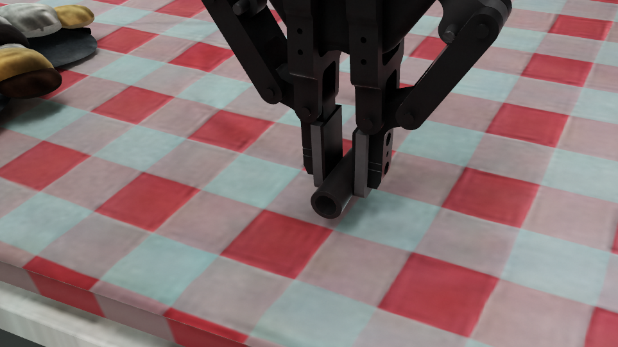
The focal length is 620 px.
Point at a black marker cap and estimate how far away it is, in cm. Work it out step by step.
Location: (323, 197)
Endpoints: (327, 175), (352, 194)
Size in the image = √((352 − 327)² + (194 − 175)²) = 31 px
Physical size ≈ 1.5 cm
Distance from the camera = focal length × physical size ÷ size in the image = 620 × 1.5 ÷ 31 = 30.0 cm
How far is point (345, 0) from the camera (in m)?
0.242
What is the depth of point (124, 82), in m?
0.445
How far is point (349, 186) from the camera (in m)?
0.298
